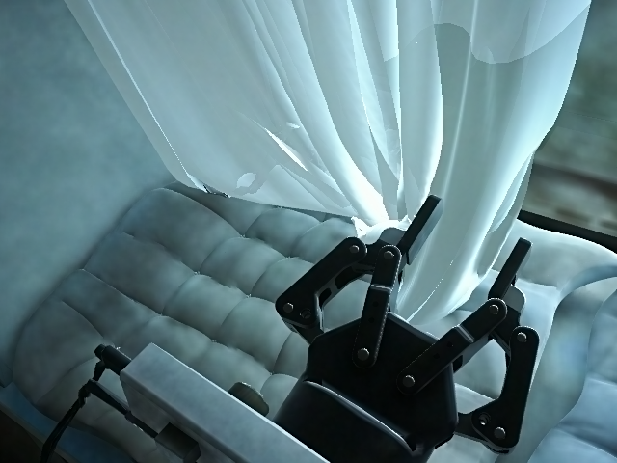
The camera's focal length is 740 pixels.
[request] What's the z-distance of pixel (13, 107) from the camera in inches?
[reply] 27.8
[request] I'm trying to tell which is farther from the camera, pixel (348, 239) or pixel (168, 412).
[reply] pixel (348, 239)
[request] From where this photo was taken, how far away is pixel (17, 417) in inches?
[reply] 30.3
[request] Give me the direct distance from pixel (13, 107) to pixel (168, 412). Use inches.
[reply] 20.2
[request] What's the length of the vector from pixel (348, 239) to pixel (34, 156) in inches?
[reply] 18.1
